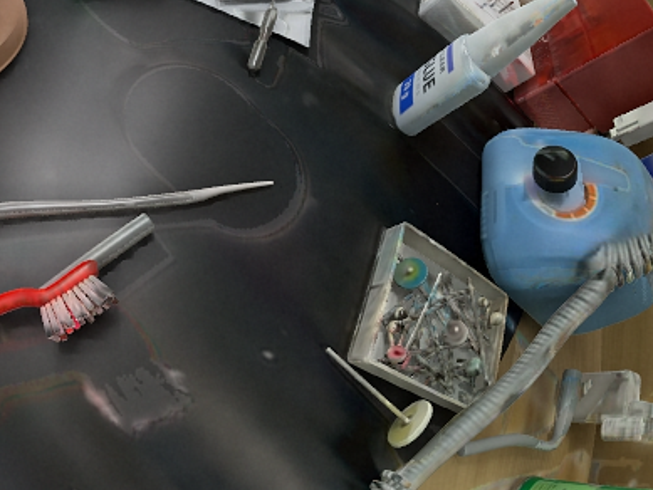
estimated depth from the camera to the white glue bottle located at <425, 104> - 202mm
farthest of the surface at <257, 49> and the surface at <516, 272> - the surface at <516, 272>
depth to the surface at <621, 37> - 227mm
